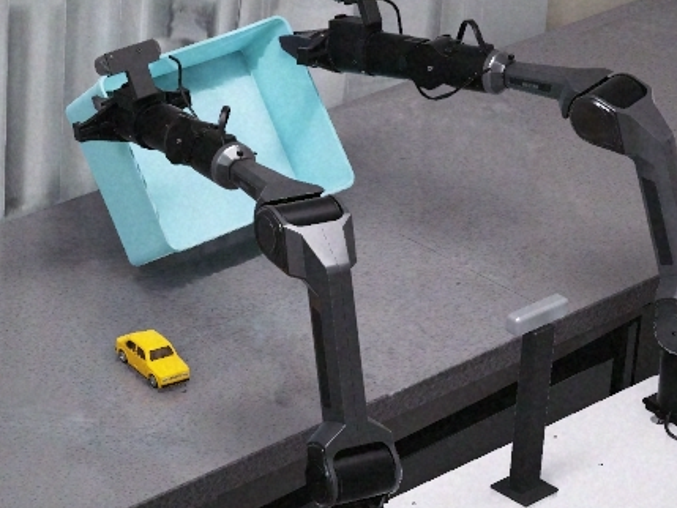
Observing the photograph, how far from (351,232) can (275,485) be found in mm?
351

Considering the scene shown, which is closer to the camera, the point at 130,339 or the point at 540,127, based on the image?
the point at 130,339

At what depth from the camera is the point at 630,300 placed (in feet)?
14.525

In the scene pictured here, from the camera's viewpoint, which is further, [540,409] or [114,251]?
[114,251]

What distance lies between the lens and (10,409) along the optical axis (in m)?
4.046

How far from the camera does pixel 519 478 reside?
4124 mm

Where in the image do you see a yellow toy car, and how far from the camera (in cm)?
(134, 352), 413.0 cm

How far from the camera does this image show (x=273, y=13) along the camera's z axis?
476.1 cm

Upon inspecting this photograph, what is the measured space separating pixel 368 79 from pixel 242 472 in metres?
1.107

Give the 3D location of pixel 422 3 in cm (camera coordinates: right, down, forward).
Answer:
(11.9, -35.7, 491.4)

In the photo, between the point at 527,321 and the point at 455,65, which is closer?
the point at 527,321

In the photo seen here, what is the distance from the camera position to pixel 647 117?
4.203 metres

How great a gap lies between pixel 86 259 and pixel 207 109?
26.7 centimetres

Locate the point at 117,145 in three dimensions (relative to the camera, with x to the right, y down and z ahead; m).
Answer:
(-0.276, -0.135, 4.304)

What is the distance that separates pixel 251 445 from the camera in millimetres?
4008

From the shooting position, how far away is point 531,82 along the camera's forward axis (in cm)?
426.5

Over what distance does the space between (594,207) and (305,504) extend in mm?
711

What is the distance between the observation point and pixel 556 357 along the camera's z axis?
4.412 metres
